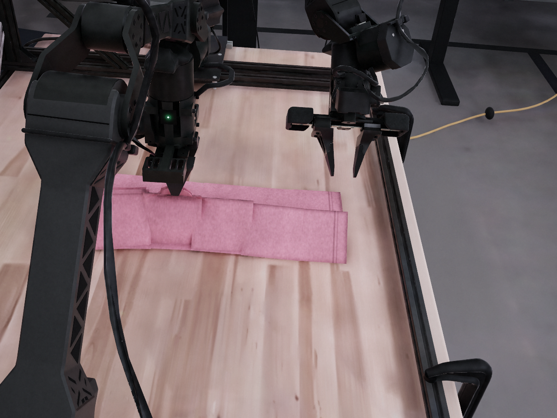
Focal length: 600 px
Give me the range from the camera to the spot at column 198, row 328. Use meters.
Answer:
Roughly 0.74 m
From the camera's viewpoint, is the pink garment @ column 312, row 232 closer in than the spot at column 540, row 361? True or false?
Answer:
True
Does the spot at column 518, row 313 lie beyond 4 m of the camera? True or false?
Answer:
False
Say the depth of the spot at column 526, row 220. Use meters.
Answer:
Roughly 2.26 m
